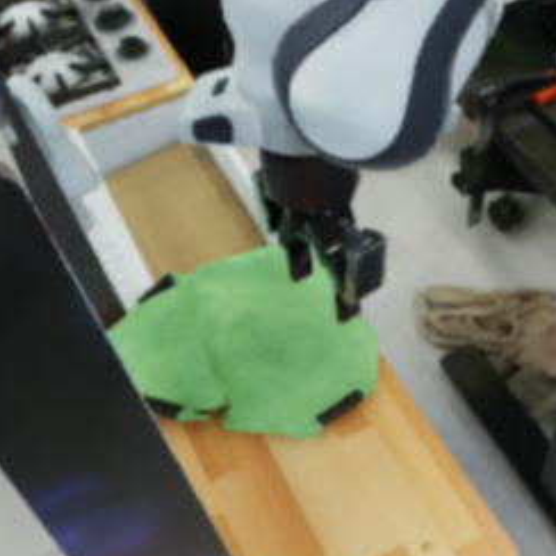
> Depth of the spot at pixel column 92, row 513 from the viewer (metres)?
0.423 metres.
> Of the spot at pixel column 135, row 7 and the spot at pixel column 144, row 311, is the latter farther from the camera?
No.
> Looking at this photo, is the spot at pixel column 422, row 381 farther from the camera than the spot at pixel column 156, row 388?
Yes.
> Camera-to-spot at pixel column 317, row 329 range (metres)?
0.834 metres.
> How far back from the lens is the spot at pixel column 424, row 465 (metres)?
0.733 metres.
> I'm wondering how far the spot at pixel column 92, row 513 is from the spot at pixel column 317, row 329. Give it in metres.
0.435 metres.
